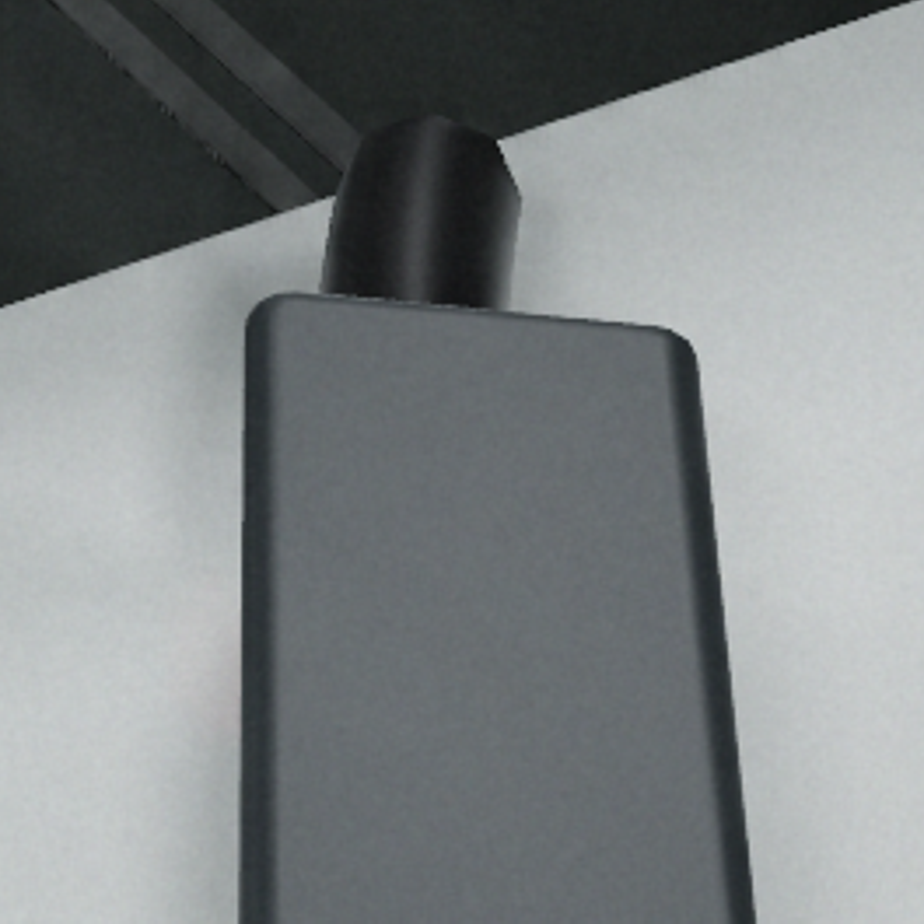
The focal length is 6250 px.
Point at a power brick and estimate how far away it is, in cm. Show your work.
Pixel: (446, 491)
Edge pixels: (242, 518), (713, 518)
Apparent span = 713 - 242 = 471 px
Physical span ~ 3.9 cm
Depth = focal length * physical span / apparent span = 6250 * 3.9 / 471 = 51.8 cm
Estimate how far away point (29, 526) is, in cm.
58.0
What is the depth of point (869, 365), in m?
0.598
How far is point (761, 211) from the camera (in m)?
0.620
